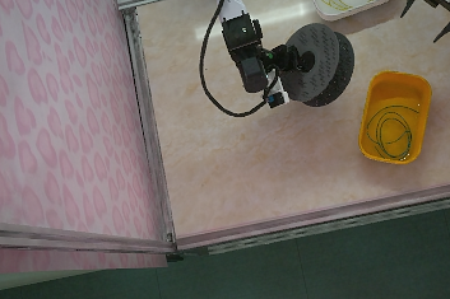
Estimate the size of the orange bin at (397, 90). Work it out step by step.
Physical span: about 24.1 cm
Edges: (386, 161), (403, 72)
Span in the image = sqrt((403 - 386)^2 + (161 - 72)^2) = 91 px
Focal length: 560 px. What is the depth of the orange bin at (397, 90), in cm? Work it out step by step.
Depth = focal length * physical span / span in the image = 560 * 24.1 / 91 = 148.3 cm
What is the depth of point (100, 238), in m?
1.042
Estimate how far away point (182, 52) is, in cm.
163.6
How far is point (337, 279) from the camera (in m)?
2.254
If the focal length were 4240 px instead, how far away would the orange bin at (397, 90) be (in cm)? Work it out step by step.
Depth = focal length * physical span / span in the image = 4240 * 24.1 / 91 = 1122.9 cm
